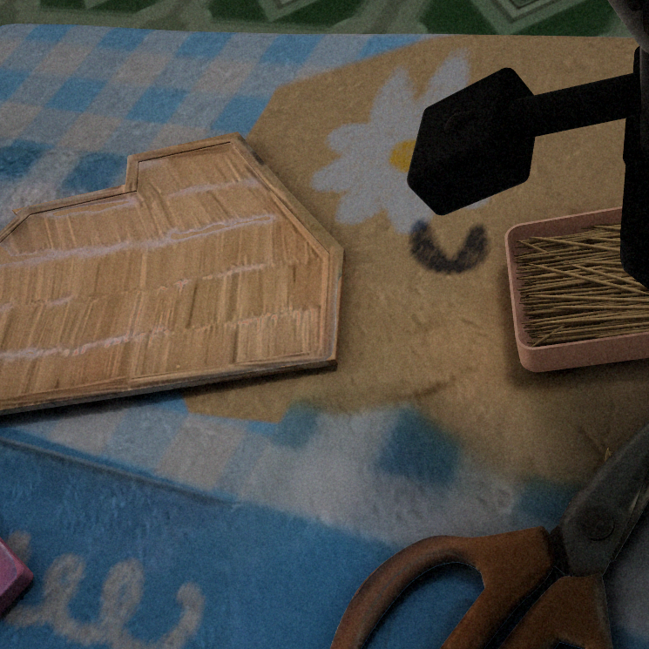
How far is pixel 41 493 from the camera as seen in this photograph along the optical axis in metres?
0.48

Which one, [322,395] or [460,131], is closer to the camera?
[460,131]

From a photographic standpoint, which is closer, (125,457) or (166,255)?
(125,457)

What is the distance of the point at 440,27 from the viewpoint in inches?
60.39

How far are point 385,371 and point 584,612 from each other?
0.16 m

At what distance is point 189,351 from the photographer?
49.4 centimetres

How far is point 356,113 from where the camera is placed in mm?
583

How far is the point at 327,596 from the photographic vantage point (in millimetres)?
396

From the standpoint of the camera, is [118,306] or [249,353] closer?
[249,353]

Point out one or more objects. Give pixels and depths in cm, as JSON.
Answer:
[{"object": "tan craft panel", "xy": [147, 317], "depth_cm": 51.8}, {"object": "orange-handled scissors", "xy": [517, 576], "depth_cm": 36.4}]

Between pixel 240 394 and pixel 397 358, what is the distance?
0.276 feet

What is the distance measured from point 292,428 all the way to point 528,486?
121 mm

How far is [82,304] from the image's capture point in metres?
0.54

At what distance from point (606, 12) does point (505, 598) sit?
4.212 ft

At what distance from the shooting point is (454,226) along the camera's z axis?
503mm

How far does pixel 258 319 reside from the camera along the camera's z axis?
49.4 centimetres

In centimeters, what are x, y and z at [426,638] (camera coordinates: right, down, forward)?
(4.2, 13.0, 37.3)

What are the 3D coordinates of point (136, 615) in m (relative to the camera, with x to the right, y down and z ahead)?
(-0.086, 0.134, 0.418)
